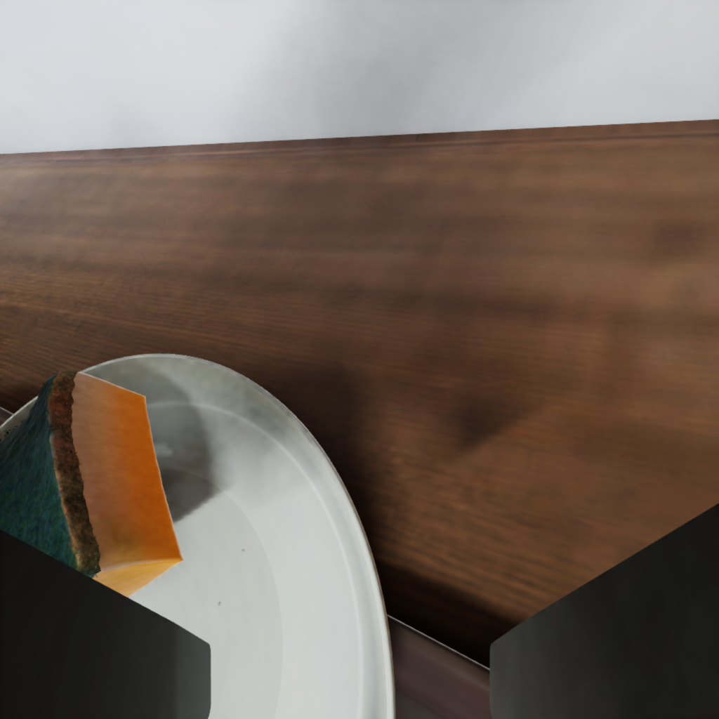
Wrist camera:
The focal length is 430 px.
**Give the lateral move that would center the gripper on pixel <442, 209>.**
Best guess: 4.2 cm to the right.

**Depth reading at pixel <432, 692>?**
11.6 cm, roughly.

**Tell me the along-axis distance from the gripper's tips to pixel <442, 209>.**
13.5 cm from the fingertips.

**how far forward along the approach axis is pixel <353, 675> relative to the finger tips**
About 4.0 cm.

